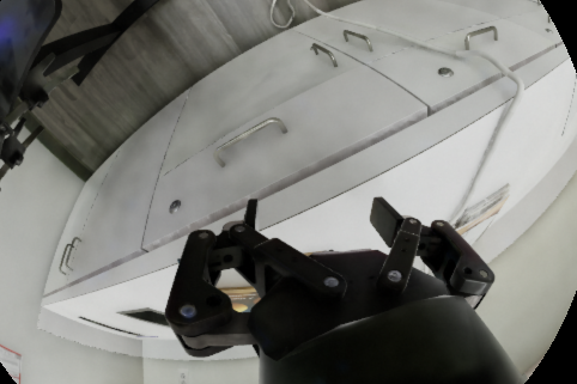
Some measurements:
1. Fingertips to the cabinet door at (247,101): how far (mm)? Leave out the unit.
323
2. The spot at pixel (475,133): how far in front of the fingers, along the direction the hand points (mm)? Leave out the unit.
25
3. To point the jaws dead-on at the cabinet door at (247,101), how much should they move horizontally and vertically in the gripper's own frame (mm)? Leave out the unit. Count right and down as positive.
[-81, -77]
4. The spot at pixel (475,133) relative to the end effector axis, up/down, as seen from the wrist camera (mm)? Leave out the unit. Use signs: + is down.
-65
